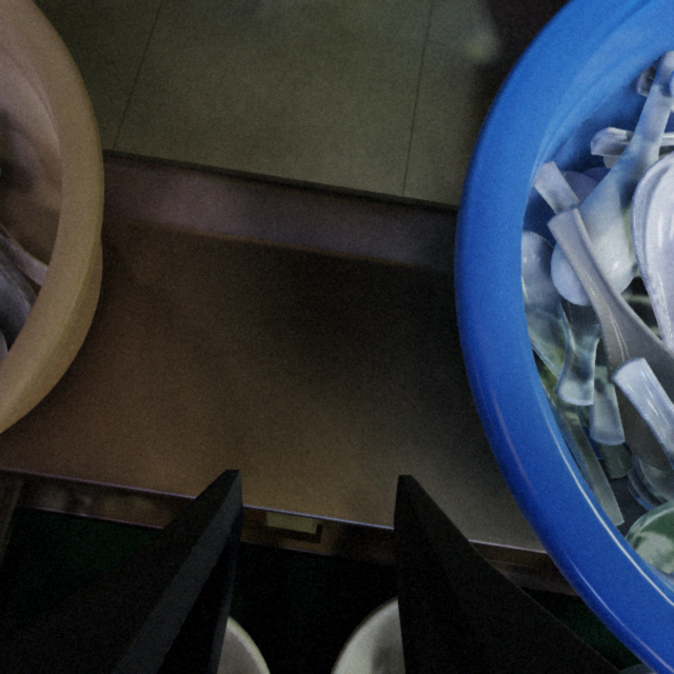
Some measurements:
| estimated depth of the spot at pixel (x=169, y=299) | 293 millimetres |
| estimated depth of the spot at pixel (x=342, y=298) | 299 millimetres |
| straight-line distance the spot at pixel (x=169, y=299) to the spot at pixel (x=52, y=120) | 108 millimetres |
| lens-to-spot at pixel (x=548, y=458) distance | 160 millimetres |
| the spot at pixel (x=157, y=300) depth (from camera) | 293 millimetres |
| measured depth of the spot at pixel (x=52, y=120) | 217 millimetres |
